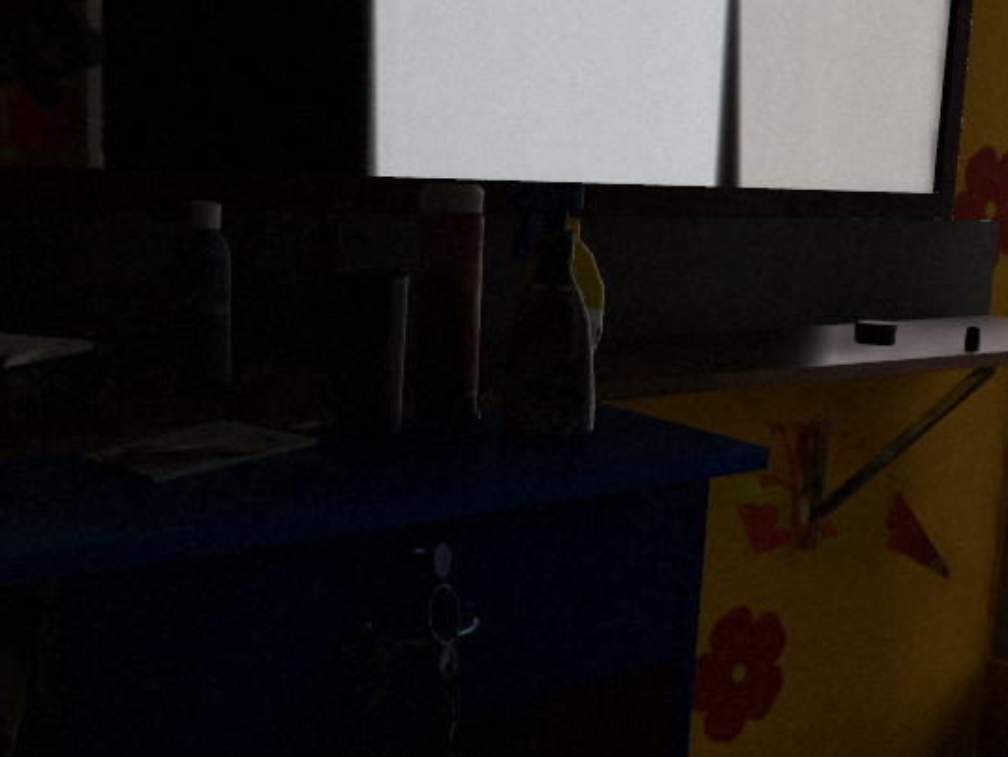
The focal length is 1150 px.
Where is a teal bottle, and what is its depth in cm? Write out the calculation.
Pixel: (205, 314)
Endpoints: (205, 229), (205, 388)
Span in the image = 388 - 229 = 159 px
Physical span: about 14.5 cm
Distance from the camera = focal length * physical span / span in the image = 1150 * 14.5 / 159 = 104.9 cm
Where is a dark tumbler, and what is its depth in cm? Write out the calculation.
Pixel: (357, 412)
Endpoints: (371, 268), (371, 439)
Span in the image = 439 - 268 = 171 px
Physical span: about 13.4 cm
Distance from the camera = focal length * physical span / span in the image = 1150 * 13.4 / 171 = 90.1 cm
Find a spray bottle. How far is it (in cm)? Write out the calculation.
Pixel: (534, 357)
Endpoints: (544, 441), (560, 259)
Span in the image = sqrt((560 - 544)^2 + (441 - 259)^2) = 183 px
Physical span: about 13.7 cm
Distance from the camera = focal length * physical span / span in the image = 1150 * 13.7 / 183 = 86.1 cm
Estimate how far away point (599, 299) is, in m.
1.17
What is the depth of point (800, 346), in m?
1.46
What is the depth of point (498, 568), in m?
0.78
